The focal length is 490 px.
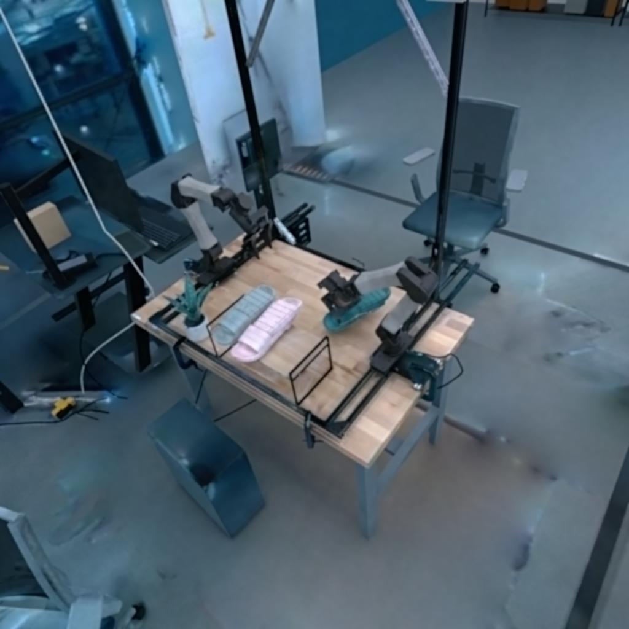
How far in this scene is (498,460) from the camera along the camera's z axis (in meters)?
2.368

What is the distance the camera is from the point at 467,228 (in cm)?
292.5

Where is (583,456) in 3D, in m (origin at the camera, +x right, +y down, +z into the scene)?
(1.284, 0.679, 2.335)

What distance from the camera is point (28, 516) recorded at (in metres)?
2.424

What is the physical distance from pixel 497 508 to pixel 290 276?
4.602 feet

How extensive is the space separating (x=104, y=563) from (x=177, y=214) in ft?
5.605

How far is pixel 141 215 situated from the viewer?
2.561m

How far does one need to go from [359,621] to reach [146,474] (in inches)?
49.42

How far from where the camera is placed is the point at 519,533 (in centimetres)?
211.9

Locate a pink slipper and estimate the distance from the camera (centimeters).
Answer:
(241, 354), 167.1 centimeters

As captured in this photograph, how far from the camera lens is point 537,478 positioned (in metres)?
2.283

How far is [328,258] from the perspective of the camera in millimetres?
2270

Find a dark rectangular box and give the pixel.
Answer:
[234, 485]

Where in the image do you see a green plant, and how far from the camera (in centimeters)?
[198, 319], 194.1 centimeters

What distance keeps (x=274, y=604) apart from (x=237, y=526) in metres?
0.361

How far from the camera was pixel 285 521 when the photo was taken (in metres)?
2.267

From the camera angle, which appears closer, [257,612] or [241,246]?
[241,246]

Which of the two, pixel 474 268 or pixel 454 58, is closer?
pixel 454 58

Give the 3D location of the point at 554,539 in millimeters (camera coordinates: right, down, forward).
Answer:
(1023, 961, 2086)
